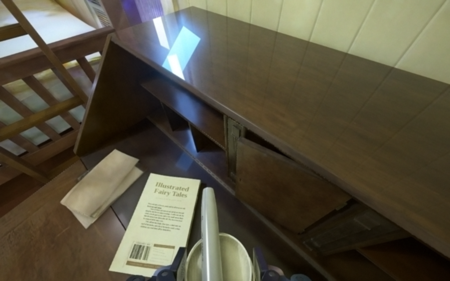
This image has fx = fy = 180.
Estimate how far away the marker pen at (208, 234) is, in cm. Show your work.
True size: about 1.6 cm
Edges: (201, 235), (218, 233)
Size in pixels = sqrt((218 - 201)^2 + (235 - 233)^2) = 17 px
Depth = focal length * true size / size in pixels = 180 * 1.6 / 17 = 16.9 cm
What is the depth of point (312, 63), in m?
0.317
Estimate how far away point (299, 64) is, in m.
0.316
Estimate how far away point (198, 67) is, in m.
0.319
